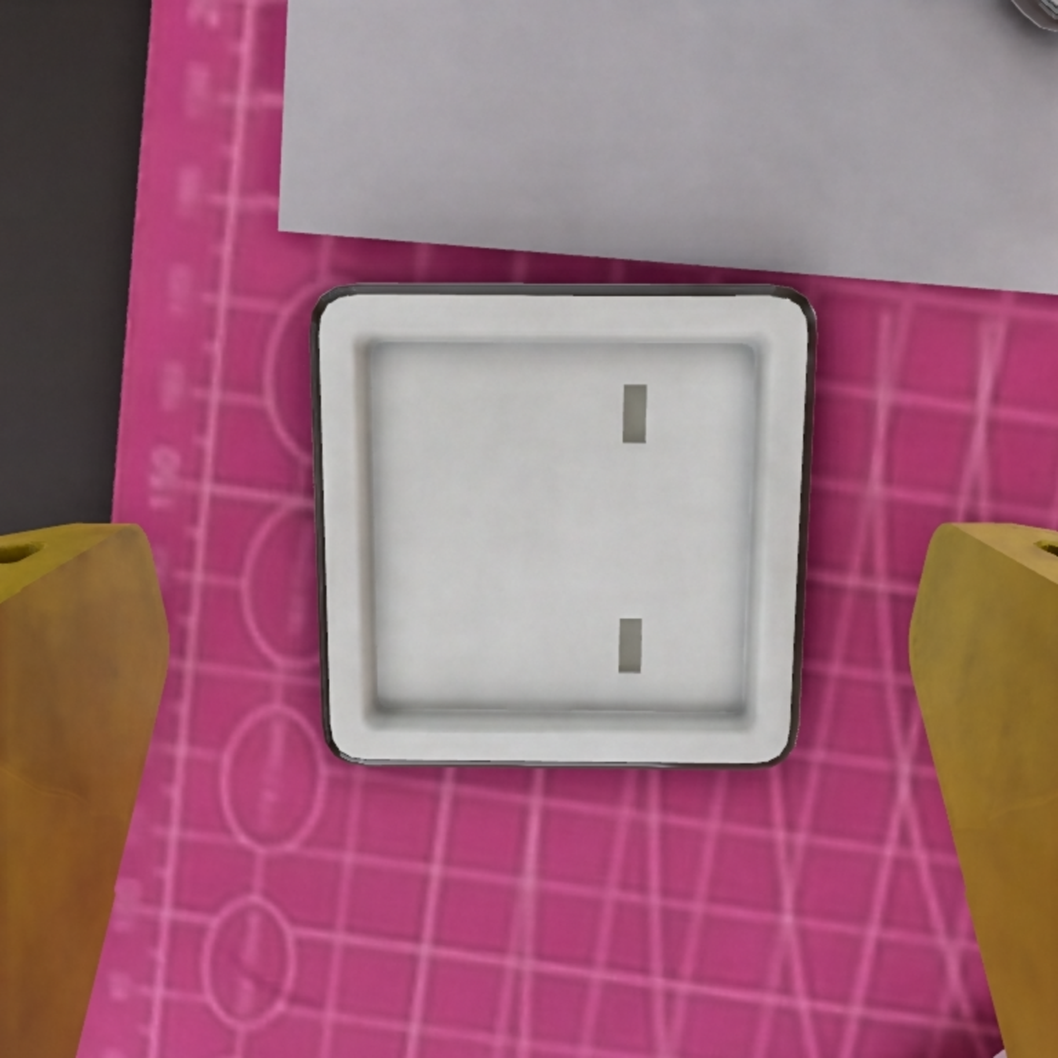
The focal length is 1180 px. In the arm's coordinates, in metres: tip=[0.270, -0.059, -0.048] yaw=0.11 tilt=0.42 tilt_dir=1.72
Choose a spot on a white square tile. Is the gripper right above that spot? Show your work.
White square tile: at (547, 601)
Going straight down, the gripper lands at: (542, 530)
Error right in the picture ≈ 0.001 m
Error up in the picture ≈ -0.007 m
Picture right, in the arm's axes = (cos(yaw), sin(yaw)) = (cos(0.11), sin(0.11)) = (0.994, 0.110)
Picture up, in the arm's axes = (-sin(yaw), cos(yaw)) = (-0.110, 0.994)
Move = error right × picture right + error up × picture up = 0.001 × (0.994, 0.110) + (-0.007) × (-0.110, 0.994) = (0.002, -0.007) m
Target = tip + move = (0.270, -0.059) + (0.002, -0.007) = (0.272, -0.066) m
Length of the move = √(0.002² + (-0.007)²) = 0.007 m
Lined up (within 0.02 m)? 0.007 < 0.02, so yes
